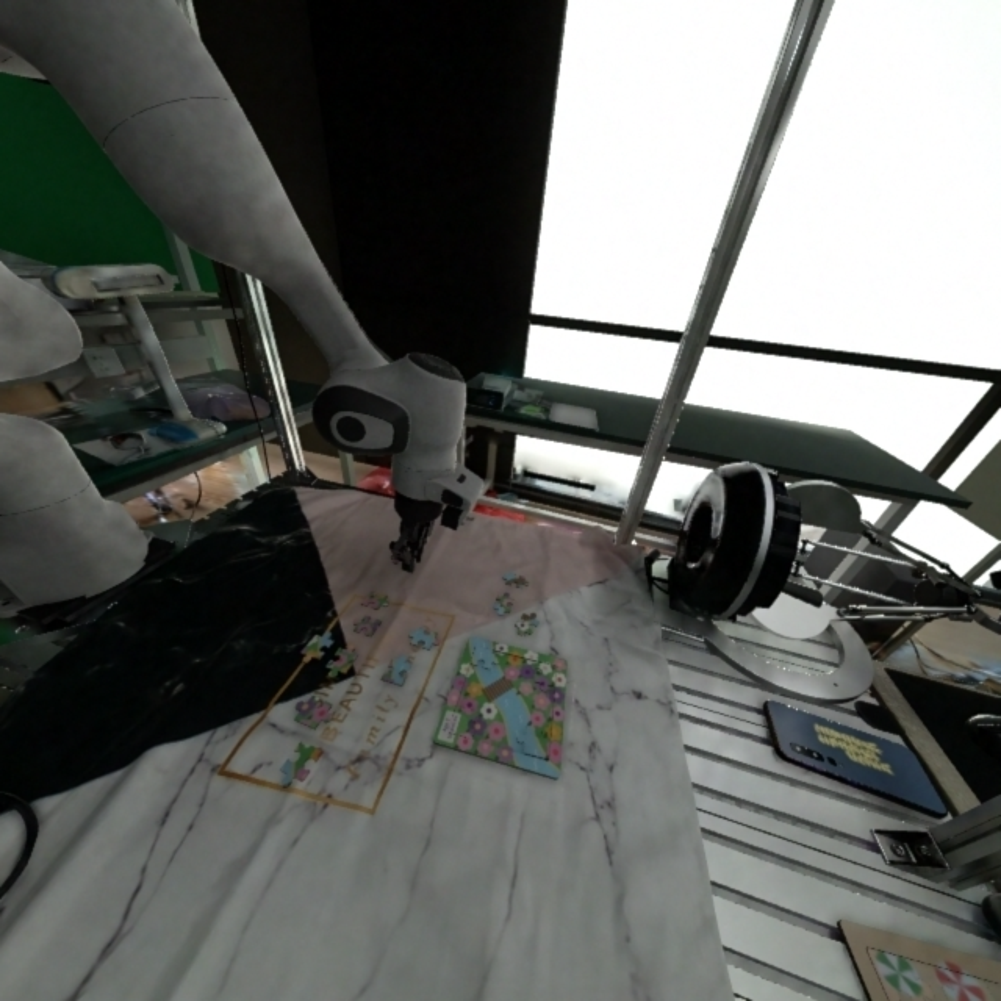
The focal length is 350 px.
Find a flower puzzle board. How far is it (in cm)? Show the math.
Pixel: (521, 698)
Opposite edges: (450, 688), (562, 720)
Span in pixels = √((562 - 450)² + (720 - 688)²) = 116 px
True span ≈ 14.8 cm
Distance from the camera = focal length × true span / span in pixels = 350 × 14.8 / 116 = 44.7 cm
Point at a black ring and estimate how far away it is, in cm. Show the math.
Pixel: (756, 534)
Opposite edges: (769, 689), (864, 521)
Span in pixels = √((864 - 769)² + (689 - 521)²) = 193 px
True span ≈ 27.2 cm
Distance from the camera = focal length × true span / span in pixels = 350 × 27.2 / 193 = 49.3 cm
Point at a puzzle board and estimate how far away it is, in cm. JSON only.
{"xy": [856, 937], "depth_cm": 30.9}
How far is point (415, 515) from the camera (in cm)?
51.0
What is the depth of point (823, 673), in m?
0.538
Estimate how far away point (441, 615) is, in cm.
56.5
